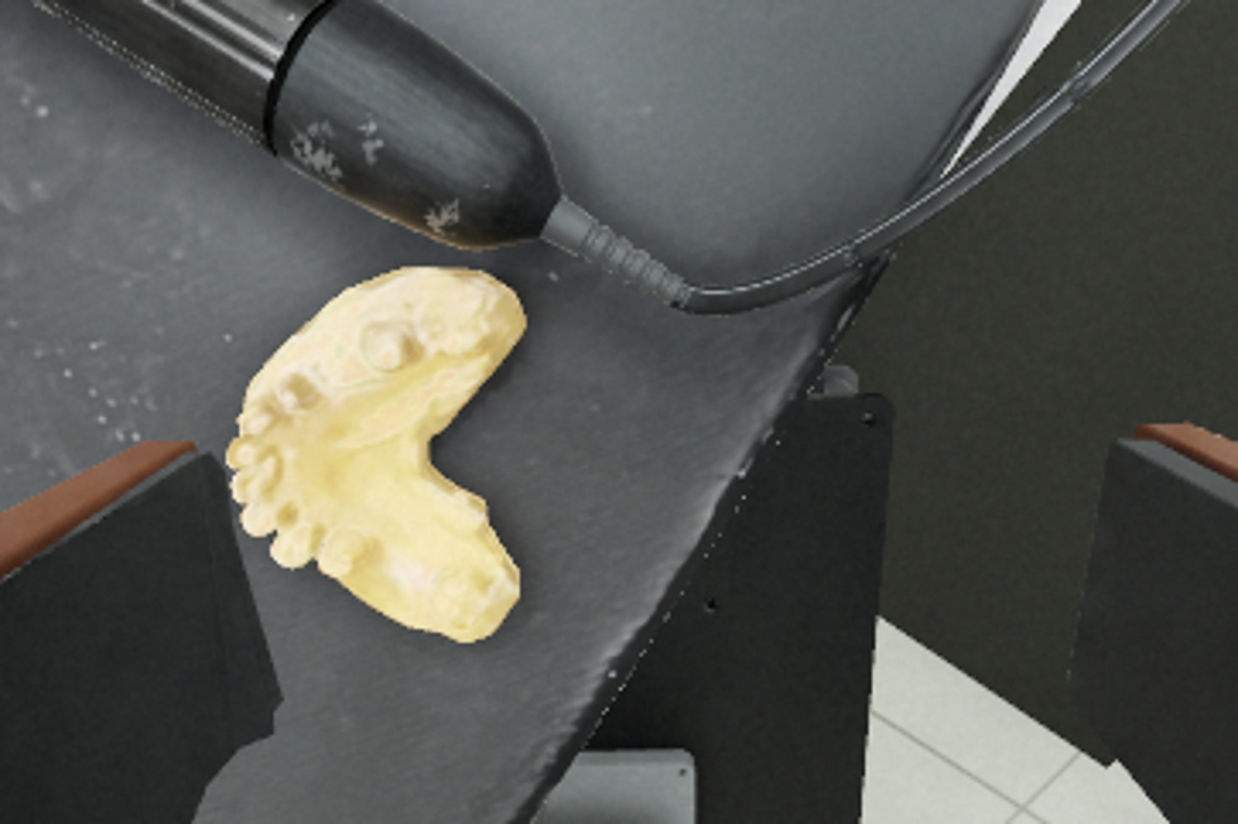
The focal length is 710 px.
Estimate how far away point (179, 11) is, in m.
0.100
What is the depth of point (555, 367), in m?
0.143
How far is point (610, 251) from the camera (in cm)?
11.8
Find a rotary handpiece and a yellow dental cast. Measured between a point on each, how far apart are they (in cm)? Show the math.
Rotary handpiece: pixel (490, 189), depth ≈ 10.7 cm
Yellow dental cast: pixel (323, 394), depth ≈ 12.8 cm
Offset in the image plane ≈ 4.7 cm
Depth offset = 12.8 − 10.7 = 2.1 cm
Total distance = √(offset in the image plane² + depth offset²) = √(4.7² + 2.1²) = 5.1 cm
